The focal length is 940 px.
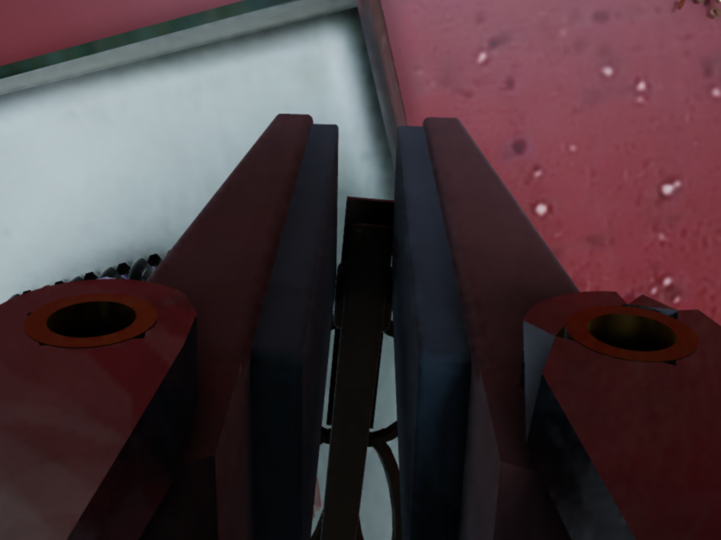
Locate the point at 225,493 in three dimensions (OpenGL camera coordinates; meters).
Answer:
(-0.006, -0.011, -0.045)

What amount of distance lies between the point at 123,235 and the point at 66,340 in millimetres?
164

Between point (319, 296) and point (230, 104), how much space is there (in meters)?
0.12

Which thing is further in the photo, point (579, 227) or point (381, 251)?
point (579, 227)

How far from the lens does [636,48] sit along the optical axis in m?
0.19

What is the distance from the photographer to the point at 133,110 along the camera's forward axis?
19.0 cm

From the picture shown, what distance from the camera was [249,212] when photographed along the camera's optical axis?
0.243ft

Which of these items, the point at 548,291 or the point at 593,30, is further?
the point at 593,30

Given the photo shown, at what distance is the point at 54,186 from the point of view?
0.20 meters

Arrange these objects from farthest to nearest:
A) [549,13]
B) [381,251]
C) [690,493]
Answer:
[549,13] → [381,251] → [690,493]

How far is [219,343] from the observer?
0.05 meters

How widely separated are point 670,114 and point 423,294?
146mm

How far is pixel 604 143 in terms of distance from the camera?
0.19 metres

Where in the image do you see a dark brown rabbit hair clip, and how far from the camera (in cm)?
[363,220], 11.1 cm

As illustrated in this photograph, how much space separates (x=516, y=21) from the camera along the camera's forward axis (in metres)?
0.18

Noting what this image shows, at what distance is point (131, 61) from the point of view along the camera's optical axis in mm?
185

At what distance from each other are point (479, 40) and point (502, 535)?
0.510ft

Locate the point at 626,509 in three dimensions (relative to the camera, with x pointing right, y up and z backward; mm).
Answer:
(9, -8, -31)
